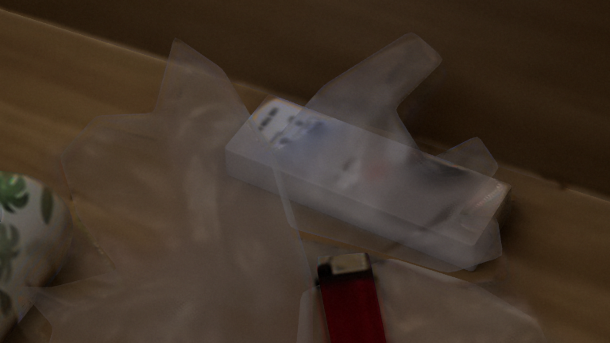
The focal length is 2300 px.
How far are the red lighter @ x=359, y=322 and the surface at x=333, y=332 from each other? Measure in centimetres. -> 1 cm
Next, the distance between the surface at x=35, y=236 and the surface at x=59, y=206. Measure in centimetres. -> 2 cm
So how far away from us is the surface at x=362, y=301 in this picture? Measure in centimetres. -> 90 cm
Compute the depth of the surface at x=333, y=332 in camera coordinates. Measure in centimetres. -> 89 cm
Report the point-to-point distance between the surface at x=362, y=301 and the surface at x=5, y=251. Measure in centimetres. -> 14 cm
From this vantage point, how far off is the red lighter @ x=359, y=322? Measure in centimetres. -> 89 cm
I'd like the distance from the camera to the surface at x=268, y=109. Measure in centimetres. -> 97 cm
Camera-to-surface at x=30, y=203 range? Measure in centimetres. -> 89 cm
